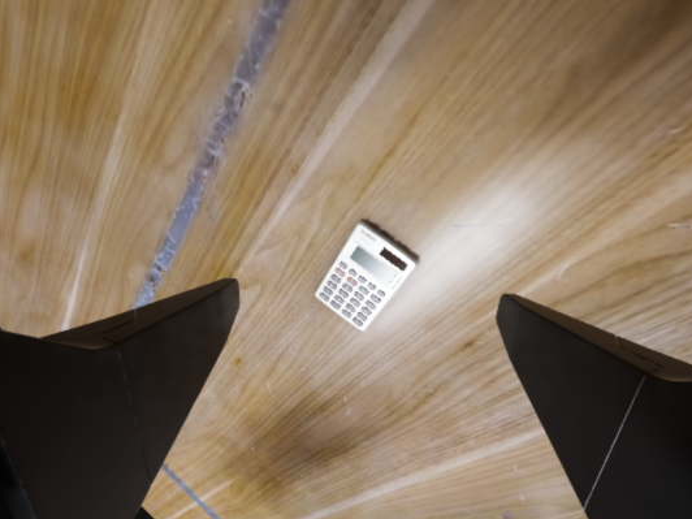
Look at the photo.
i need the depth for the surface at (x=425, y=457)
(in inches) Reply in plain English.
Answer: Around 13.3 inches.
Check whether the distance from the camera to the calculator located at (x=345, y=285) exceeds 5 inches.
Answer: Yep
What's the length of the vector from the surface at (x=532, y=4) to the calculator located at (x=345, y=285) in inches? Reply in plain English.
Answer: About 8.4 inches, straight-line.
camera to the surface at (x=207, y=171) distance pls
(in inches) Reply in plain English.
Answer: The camera is 12.1 inches from the surface at (x=207, y=171).
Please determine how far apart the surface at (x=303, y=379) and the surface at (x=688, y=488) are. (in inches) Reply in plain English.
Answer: Somewhere around 13.3 inches.
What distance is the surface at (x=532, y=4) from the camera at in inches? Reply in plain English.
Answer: Roughly 7.0 inches.
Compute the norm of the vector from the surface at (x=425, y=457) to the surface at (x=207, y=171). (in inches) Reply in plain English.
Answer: I get 13.5 inches.
